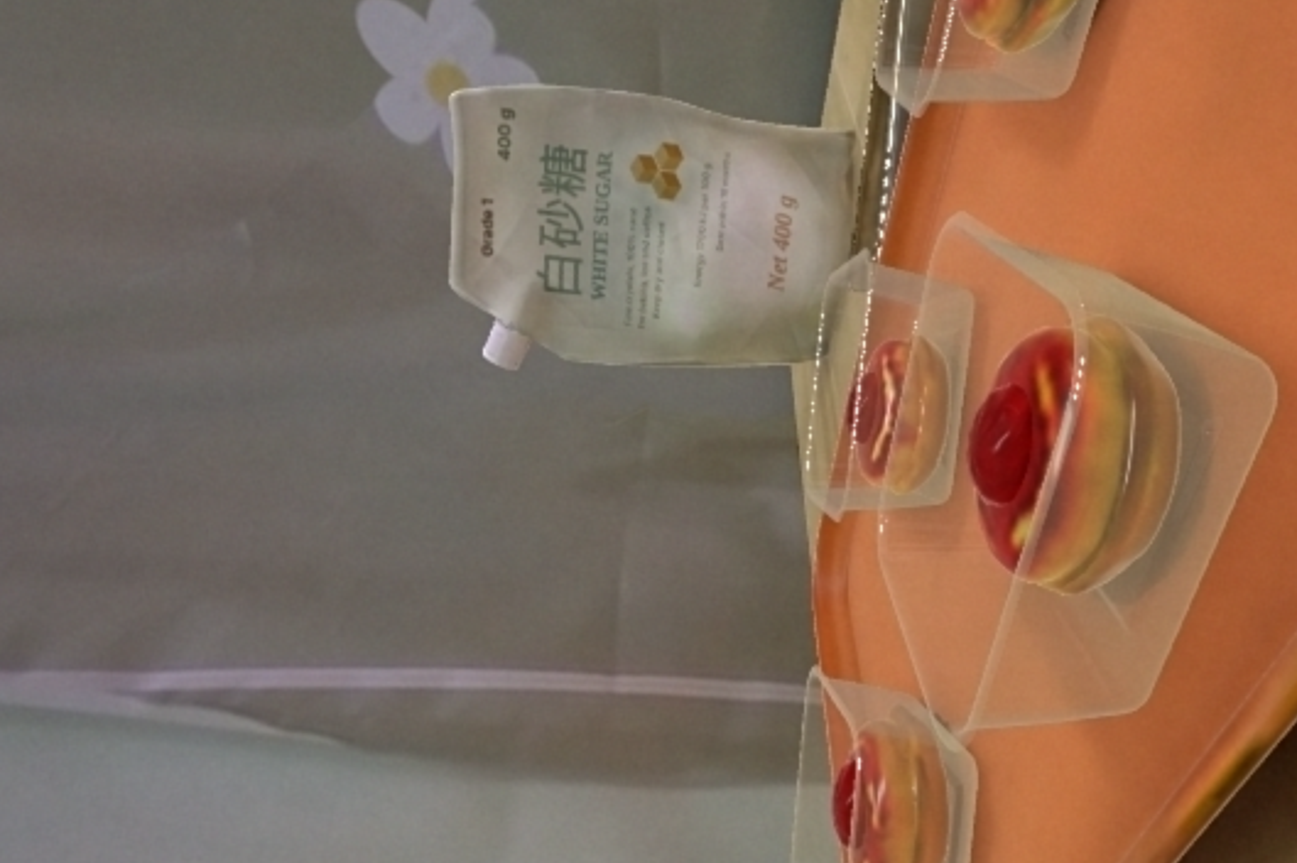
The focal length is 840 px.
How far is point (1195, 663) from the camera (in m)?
0.115
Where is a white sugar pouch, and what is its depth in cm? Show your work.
Location: (717, 263)
Opposite edges: (451, 216), (850, 242)
Apparent size = √((850 - 451)² + (242 - 216)²) = 400 px
Physical size ≈ 19.5 cm
Distance from the camera = focal length · physical size / apparent size = 840 · 19.5 / 400 = 41.0 cm
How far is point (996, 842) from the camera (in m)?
0.176
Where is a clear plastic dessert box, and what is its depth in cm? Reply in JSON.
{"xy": [920, 800], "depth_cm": 18.0}
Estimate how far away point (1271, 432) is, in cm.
10.4
